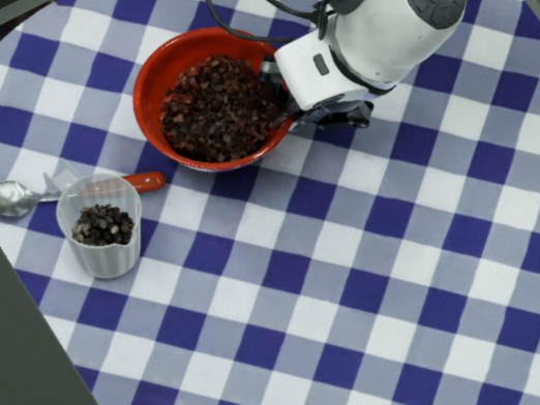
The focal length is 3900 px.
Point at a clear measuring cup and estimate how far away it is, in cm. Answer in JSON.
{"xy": [90, 257], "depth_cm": 382.4}
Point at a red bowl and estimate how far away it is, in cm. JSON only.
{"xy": [157, 79], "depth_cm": 392.3}
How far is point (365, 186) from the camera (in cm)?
391.7
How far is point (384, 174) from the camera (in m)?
3.92
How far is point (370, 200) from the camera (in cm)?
390.8
